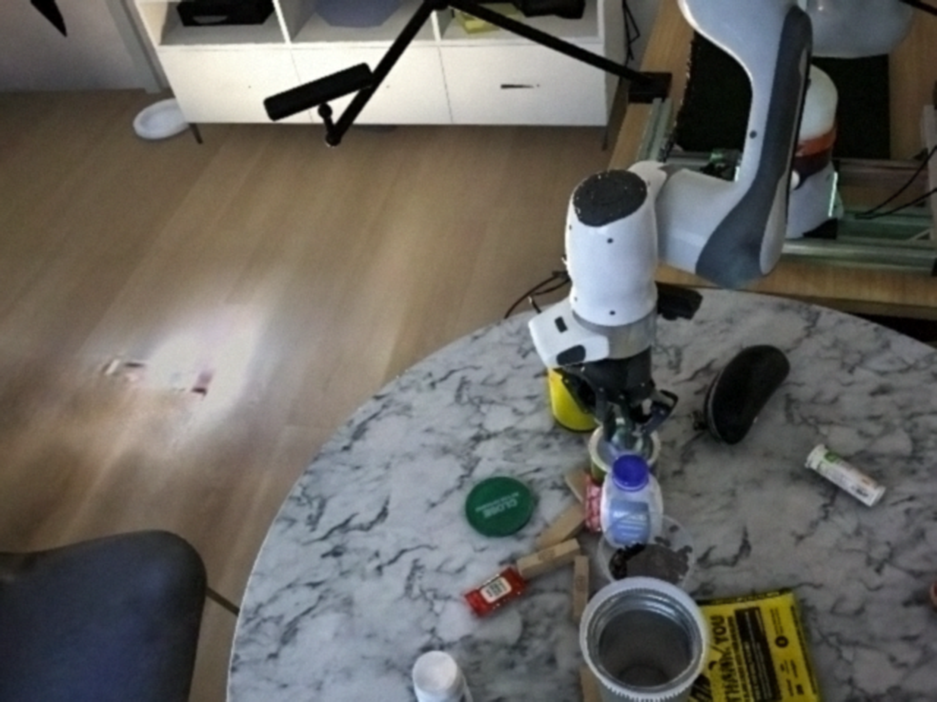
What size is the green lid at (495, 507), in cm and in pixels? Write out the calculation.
Actual size ≈ 8.5 cm
Opposite edges: (465, 507), (532, 507)
Size in pixels = 532 − 465 = 67 px
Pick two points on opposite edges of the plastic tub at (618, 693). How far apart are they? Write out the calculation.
Actual size ≈ 11.7 cm
Opposite edges: (579, 639), (710, 639)
Size in pixels = 710 − 579 = 131 px
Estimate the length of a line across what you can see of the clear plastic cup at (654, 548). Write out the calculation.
Actual size ≈ 9.9 cm
Opposite edges: (598, 543), (696, 553)
Size in pixels = √((696 − 598)² + (553 − 543)²) = 99 px
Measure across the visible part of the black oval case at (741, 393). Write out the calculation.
Actual size ≈ 7.0 cm
Opposite edges: (715, 375), (762, 407)
Size in pixels = √((762 − 715)² + (407 − 375)²) = 57 px
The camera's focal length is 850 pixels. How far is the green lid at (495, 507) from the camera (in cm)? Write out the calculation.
Distance from the camera = focal length × actual size ÷ size in pixels = 850 × 8.5 ÷ 67 = 107.8 cm
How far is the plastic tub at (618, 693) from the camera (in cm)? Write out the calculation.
Distance from the camera = focal length × actual size ÷ size in pixels = 850 × 11.7 ÷ 131 = 75.9 cm
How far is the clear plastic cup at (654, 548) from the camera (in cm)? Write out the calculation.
Distance from the camera = focal length × actual size ÷ size in pixels = 850 × 9.9 ÷ 99 = 85.0 cm
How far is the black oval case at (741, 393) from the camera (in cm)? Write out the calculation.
Distance from the camera = focal length × actual size ÷ size in pixels = 850 × 7.0 ÷ 57 = 104.4 cm
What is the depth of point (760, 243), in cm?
78.6
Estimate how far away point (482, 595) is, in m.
0.992
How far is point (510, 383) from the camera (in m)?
1.222
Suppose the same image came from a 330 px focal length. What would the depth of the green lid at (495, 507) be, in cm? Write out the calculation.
Distance from the camera = focal length × actual size ÷ size in pixels = 330 × 8.5 ÷ 67 = 41.9 cm
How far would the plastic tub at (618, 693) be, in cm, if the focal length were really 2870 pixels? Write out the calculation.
Distance from the camera = focal length × actual size ÷ size in pixels = 2870 × 11.7 ÷ 131 = 256.3 cm
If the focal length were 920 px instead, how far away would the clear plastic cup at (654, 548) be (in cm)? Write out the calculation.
Distance from the camera = focal length × actual size ÷ size in pixels = 920 × 9.9 ÷ 99 = 92.0 cm
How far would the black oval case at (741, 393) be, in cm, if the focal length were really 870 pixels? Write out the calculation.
Distance from the camera = focal length × actual size ÷ size in pixels = 870 × 7.0 ÷ 57 = 106.8 cm
